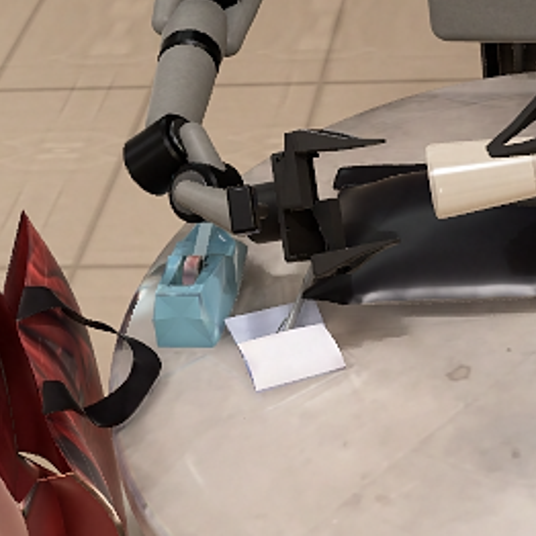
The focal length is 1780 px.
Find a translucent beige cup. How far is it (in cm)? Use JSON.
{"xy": [451, 166], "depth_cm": 159.4}
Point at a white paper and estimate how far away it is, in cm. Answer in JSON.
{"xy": [295, 363], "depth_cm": 170.6}
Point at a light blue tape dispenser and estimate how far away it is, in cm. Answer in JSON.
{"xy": [203, 324], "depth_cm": 174.6}
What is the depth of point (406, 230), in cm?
180.3
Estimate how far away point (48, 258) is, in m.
1.802
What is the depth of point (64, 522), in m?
1.636
